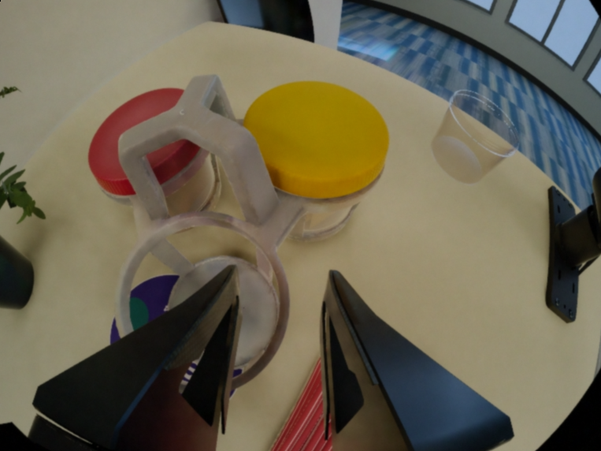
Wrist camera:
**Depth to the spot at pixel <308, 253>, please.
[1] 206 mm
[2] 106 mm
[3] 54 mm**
[1]

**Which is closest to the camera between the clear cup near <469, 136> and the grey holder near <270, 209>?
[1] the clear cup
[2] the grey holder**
[2]

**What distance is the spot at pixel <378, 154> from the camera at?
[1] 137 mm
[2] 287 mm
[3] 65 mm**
[1]

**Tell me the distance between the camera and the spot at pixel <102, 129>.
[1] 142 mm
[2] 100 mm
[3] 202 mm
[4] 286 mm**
[1]

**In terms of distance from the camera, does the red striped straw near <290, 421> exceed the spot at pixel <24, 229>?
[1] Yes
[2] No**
[2]

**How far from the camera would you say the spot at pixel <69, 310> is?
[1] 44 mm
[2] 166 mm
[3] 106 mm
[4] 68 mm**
[2]

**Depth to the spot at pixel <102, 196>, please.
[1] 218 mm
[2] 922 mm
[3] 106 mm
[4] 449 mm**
[1]

